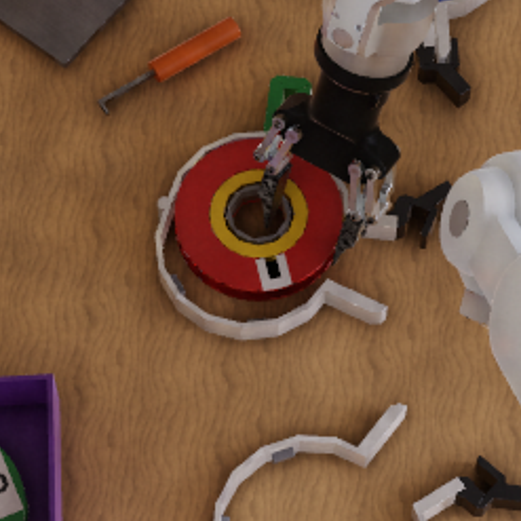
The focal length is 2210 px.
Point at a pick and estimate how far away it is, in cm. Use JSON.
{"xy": [180, 51], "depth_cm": 172.0}
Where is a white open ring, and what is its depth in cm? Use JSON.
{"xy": [182, 304], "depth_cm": 162.9}
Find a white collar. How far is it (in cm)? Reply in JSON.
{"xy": [425, 507], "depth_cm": 157.3}
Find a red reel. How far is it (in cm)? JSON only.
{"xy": [321, 203], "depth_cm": 166.9}
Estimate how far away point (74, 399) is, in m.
1.613
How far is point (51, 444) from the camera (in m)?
1.541
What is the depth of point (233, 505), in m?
1.589
